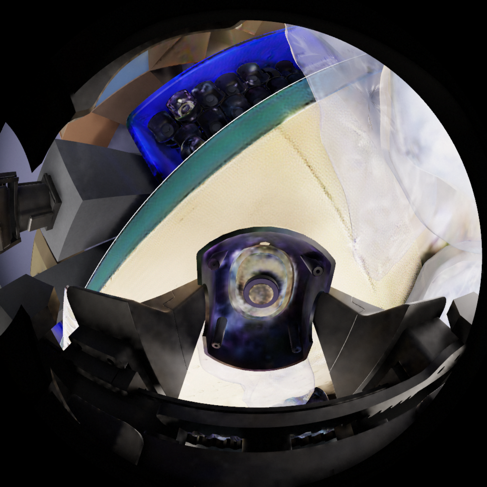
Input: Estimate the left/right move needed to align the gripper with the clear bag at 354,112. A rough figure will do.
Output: About 3 in right.
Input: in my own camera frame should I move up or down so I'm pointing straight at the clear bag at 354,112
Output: Up in the wrist-cam view.
